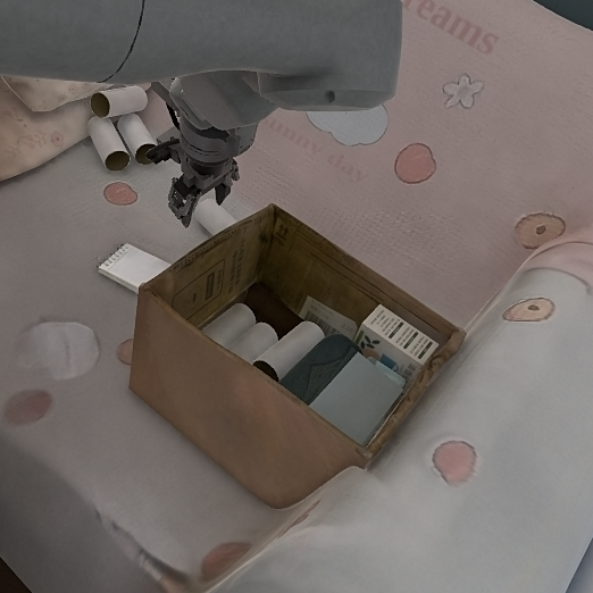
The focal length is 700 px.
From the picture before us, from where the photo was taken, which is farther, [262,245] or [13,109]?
[13,109]

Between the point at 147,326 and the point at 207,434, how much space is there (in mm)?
152

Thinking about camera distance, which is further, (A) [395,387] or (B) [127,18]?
(A) [395,387]

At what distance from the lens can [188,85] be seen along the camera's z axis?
25.53 inches

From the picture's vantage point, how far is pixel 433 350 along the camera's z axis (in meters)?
0.844

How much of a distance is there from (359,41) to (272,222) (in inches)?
20.92

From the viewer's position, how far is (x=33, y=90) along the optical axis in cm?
111.4

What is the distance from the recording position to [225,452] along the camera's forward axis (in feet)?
2.715

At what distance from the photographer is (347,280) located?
890mm

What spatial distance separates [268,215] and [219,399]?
0.850ft

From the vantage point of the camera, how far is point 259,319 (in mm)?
1027

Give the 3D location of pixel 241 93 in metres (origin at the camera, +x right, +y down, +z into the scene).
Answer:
(-0.044, -0.162, 0.556)

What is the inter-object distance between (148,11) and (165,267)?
2.460 ft

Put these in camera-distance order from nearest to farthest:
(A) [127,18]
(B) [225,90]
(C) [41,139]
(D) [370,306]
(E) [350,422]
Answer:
(A) [127,18] → (B) [225,90] → (E) [350,422] → (D) [370,306] → (C) [41,139]

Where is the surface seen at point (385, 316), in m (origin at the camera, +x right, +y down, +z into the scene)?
(0.110, 0.025, 0.863)

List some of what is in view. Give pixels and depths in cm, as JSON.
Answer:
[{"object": "white paper tube", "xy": [107, 145], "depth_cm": 115.8}, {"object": "dark glasses case", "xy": [307, 379], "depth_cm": 79.0}]

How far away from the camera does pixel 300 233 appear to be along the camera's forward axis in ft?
2.955

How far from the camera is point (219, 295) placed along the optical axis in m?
0.905
